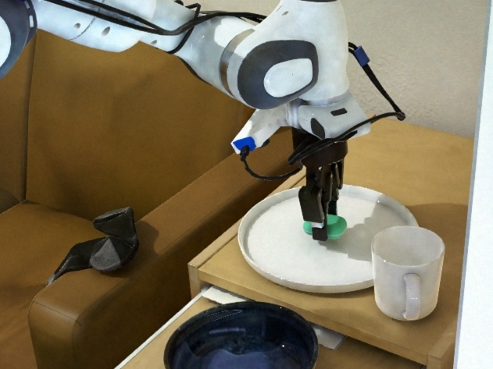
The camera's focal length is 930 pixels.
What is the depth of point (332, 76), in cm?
119.2
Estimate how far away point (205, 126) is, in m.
1.754
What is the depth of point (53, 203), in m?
2.030
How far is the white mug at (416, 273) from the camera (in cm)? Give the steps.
Physical size: about 8.5 cm
Opposite edges: (373, 273), (441, 273)
Size in pixels = 441 - 373 = 68 px
Distance = focal length * physical size / size in pixels = 930 * 8.5 / 68 = 116.2 cm
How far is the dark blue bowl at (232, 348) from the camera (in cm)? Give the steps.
Physical size: about 18.8 cm
Opposite edges: (164, 354), (317, 354)
Size in pixels = 317 - 164 = 153 px
Distance = focal length * physical size / size in pixels = 930 * 18.8 / 153 = 114.3 cm
